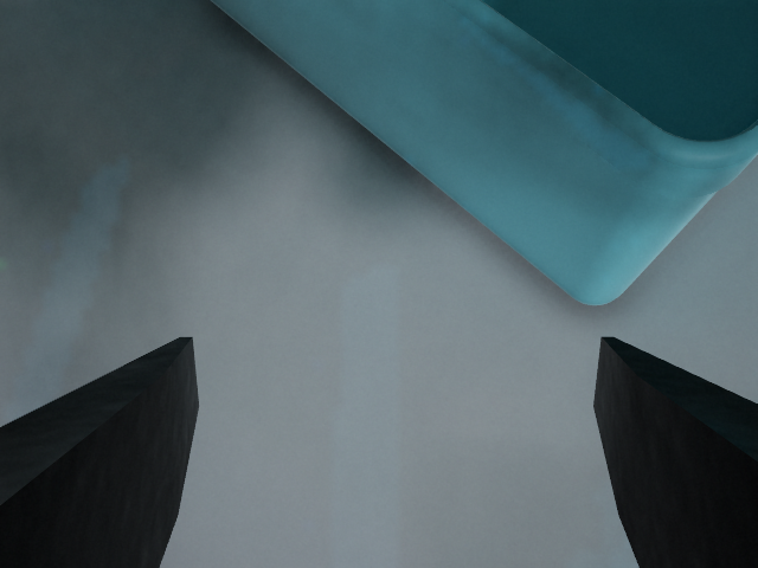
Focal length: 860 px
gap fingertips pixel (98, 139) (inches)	7.5
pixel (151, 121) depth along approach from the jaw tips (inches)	6.8
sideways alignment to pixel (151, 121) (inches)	2.9 to the left
